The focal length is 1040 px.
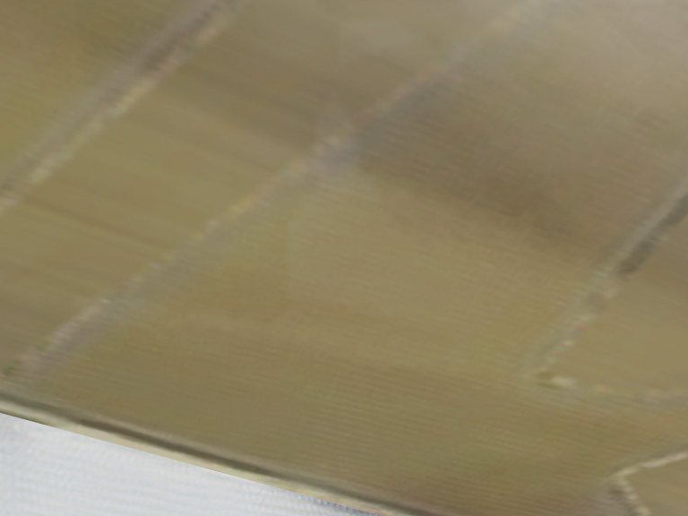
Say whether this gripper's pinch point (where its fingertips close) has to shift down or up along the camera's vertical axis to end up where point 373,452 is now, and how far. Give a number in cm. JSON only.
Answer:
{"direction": "down", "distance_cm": 5.1}

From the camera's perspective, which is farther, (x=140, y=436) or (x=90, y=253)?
(x=140, y=436)

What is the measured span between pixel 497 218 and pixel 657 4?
0.045 meters

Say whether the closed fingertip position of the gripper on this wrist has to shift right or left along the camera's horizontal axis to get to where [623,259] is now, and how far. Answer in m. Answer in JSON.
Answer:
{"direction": "right", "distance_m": 0.052}

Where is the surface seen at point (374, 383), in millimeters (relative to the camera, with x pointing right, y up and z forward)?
(6, -25, 209)

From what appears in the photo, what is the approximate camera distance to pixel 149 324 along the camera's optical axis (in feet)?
0.642

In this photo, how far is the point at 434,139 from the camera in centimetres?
16.5

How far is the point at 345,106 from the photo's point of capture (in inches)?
6.31

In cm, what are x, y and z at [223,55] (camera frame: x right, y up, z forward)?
(-1.8, 3.0, 15.3)

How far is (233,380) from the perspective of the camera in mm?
208

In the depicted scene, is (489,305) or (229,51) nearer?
(229,51)

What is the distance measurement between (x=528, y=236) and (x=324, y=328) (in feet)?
0.140

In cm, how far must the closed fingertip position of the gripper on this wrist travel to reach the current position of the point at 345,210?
8.3

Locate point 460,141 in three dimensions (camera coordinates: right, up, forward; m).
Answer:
(0.018, 0.018, 0.166)

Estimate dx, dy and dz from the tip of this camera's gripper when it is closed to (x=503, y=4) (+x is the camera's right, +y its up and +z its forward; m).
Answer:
(0.026, 0.028, 0.056)

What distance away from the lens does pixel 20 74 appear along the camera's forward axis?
0.509 ft

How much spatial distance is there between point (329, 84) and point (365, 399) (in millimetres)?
78

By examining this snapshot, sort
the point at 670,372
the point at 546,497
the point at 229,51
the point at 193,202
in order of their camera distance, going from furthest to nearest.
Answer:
the point at 546,497 > the point at 670,372 > the point at 193,202 > the point at 229,51

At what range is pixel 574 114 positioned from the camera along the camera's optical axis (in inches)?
6.39

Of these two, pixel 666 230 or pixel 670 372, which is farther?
pixel 670 372

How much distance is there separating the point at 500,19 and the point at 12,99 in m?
0.074

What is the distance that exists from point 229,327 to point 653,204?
7.9 cm

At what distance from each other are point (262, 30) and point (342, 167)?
29 millimetres

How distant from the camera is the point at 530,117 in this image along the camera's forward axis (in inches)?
6.40

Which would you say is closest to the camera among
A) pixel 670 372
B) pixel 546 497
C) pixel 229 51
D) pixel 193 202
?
pixel 229 51

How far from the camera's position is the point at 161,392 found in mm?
211

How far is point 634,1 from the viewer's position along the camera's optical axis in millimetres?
148
